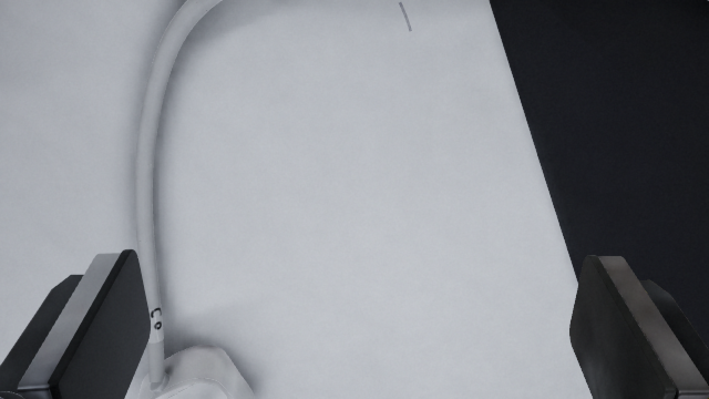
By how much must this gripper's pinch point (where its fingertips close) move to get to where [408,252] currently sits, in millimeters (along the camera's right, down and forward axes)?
(21, 10, 135)

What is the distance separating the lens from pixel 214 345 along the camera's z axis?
0.999 feet

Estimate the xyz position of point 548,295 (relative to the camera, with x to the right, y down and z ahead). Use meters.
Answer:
(0.084, 0.042, 0.287)

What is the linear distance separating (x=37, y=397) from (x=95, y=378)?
0.013 meters

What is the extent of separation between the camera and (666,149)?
0.250 meters

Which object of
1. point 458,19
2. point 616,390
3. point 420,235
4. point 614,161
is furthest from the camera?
point 420,235

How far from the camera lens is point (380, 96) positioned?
24.4 centimetres

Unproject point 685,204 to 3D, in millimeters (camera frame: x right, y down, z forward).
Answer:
(131, 2, 261)

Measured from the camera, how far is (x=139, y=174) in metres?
0.254

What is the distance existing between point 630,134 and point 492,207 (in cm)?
5.8

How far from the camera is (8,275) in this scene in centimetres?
28.8

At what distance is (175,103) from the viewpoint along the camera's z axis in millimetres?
247

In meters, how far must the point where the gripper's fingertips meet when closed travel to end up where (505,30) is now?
0.123

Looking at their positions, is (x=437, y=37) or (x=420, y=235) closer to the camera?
(x=437, y=37)

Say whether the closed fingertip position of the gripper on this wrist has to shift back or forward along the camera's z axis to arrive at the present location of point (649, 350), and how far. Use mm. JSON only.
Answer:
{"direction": "back", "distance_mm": 42}

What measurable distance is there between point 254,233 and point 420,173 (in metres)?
0.073

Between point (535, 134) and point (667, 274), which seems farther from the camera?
point (667, 274)

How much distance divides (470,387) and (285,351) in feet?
0.293

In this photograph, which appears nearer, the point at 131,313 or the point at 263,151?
the point at 131,313

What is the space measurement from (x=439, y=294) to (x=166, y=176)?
125mm

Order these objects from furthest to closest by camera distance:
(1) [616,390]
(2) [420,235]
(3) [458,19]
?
(2) [420,235]
(3) [458,19]
(1) [616,390]

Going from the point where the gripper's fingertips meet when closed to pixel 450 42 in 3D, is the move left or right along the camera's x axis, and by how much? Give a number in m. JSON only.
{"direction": "right", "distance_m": 0.033}

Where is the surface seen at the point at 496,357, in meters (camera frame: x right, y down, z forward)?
(0.066, 0.073, 0.305)

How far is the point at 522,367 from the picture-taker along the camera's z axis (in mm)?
307

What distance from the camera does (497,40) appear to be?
233 millimetres

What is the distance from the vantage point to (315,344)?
0.994 ft

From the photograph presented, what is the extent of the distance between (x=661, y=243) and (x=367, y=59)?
143 millimetres
